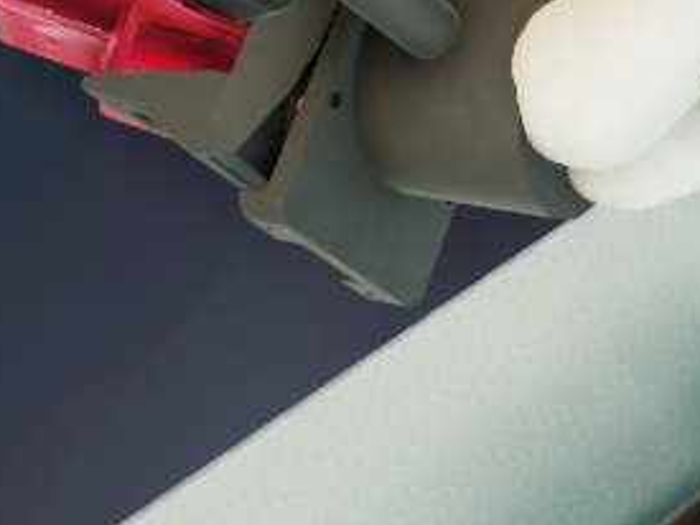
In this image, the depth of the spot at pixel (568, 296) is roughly 133.0 cm.
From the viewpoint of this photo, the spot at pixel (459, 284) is 55.9 cm away.
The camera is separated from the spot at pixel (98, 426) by 53.7 cm.
